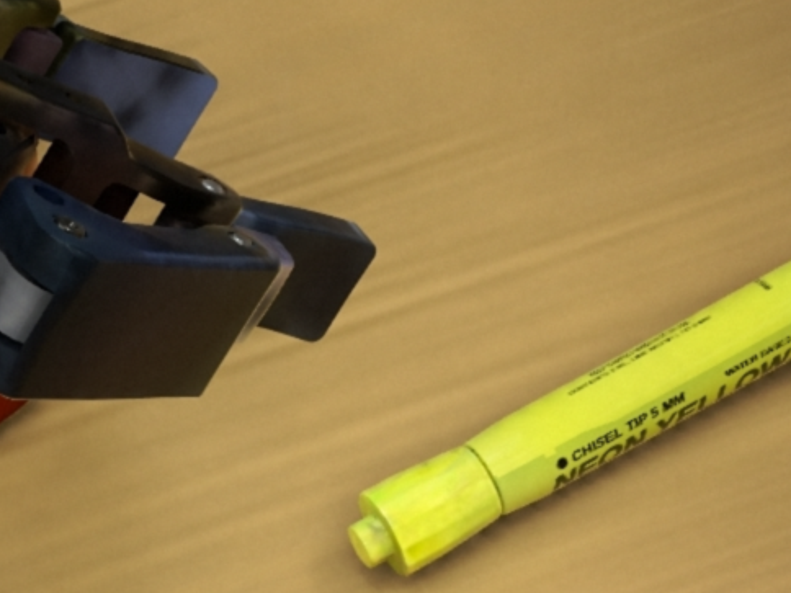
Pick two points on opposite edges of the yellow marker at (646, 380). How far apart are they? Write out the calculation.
True size ~ 1.7 cm
Endpoints: (629, 349), (671, 426)
Size in pixels = sqrt((671 - 629)**2 + (426 - 349)**2) = 88 px
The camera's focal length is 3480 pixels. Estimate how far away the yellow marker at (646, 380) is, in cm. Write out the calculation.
Distance from the camera = focal length * true size / size in pixels = 3480 * 1.7 / 88 = 67.2 cm
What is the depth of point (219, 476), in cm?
71.6
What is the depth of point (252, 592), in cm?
69.4
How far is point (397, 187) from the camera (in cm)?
76.4
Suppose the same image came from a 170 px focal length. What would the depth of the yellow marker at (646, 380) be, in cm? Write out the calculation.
Distance from the camera = focal length * true size / size in pixels = 170 * 1.7 / 88 = 3.3 cm
